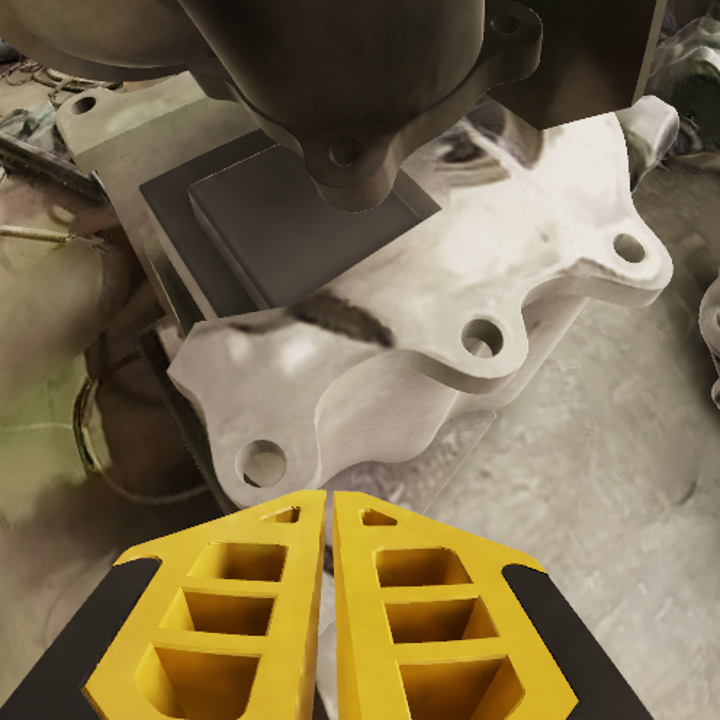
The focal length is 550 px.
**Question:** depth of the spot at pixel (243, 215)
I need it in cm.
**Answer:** 17.8 cm

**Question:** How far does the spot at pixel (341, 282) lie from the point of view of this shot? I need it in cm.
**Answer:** 16.3 cm

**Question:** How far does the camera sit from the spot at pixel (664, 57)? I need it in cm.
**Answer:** 33.3 cm

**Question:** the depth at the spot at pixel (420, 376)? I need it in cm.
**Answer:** 18.0 cm

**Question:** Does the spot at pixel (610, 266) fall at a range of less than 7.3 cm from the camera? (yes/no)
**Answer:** No

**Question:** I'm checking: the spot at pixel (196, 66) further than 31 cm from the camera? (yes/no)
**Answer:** No

